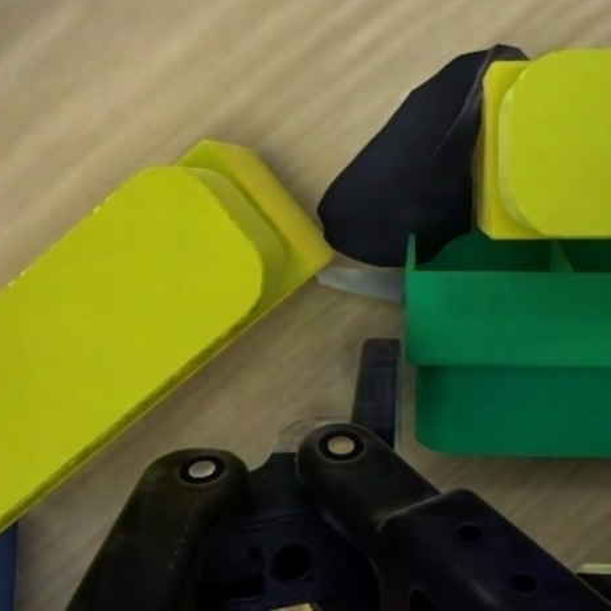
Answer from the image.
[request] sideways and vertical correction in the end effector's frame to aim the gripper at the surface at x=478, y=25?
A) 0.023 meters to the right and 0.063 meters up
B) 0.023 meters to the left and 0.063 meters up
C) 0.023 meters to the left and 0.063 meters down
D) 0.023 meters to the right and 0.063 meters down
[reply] B
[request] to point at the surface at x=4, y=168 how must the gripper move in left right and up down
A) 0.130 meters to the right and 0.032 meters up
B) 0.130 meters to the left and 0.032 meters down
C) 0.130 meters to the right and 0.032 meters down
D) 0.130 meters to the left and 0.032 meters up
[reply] D
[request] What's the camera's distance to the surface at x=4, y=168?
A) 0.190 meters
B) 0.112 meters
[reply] A
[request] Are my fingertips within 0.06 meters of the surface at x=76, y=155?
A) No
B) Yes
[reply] A
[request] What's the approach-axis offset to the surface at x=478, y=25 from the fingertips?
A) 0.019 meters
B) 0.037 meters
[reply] B
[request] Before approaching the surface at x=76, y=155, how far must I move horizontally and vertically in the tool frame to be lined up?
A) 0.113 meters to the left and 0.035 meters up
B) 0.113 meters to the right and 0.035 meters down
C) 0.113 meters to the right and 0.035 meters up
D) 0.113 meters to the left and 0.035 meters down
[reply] A
